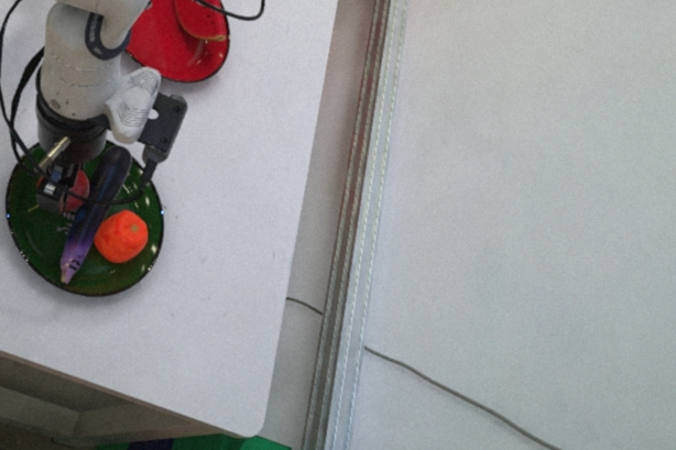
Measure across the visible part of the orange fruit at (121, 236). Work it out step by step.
Physical size ≈ 6.9 cm
Endpoints: (103, 255), (139, 218)
Size in the image = √((139 − 103)² + (255 − 218)²) = 52 px
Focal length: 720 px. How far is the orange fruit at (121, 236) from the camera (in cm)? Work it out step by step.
Depth = focal length × physical size ÷ size in the image = 720 × 6.9 ÷ 52 = 95.5 cm
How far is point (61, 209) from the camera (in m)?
0.844
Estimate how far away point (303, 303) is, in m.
1.550
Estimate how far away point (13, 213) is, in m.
0.885
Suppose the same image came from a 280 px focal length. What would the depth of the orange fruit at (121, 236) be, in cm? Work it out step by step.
Depth = focal length × physical size ÷ size in the image = 280 × 6.9 ÷ 52 = 37.2 cm
